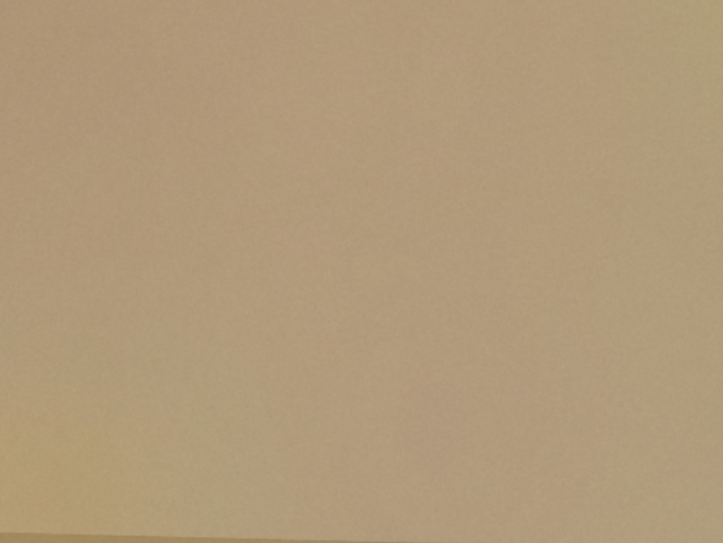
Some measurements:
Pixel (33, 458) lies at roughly 6 in from the camera.
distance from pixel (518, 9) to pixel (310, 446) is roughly 2 in
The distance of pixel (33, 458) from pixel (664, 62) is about 3 in.
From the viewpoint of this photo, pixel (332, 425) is 7 in away.
